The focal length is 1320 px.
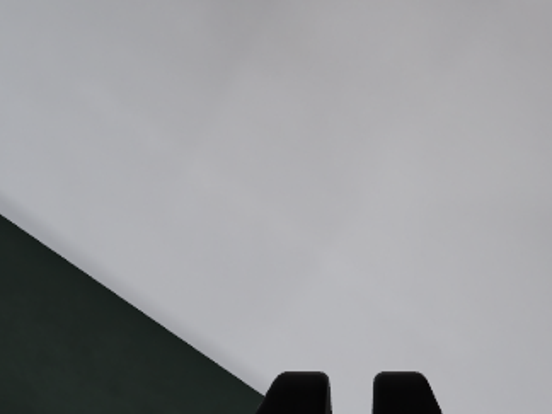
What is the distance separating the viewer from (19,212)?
45.2 cm

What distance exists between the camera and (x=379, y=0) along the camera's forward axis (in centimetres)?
35.5

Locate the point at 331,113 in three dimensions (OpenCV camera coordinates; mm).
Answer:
(16, -27, 380)

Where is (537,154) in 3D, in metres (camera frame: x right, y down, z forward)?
(0.072, -0.015, 0.360)

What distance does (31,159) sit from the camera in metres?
0.437

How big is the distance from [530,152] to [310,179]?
2.75 inches

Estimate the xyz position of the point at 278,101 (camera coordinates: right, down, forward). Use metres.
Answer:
(0.001, -0.031, 0.385)

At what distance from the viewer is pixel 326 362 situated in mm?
433

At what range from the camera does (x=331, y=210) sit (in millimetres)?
399

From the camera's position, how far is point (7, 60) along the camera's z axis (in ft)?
1.373

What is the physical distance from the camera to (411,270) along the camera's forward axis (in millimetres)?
398

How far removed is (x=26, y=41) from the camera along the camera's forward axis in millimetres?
411

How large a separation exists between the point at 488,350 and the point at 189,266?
10.1 cm

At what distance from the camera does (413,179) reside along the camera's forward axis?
38.1 cm
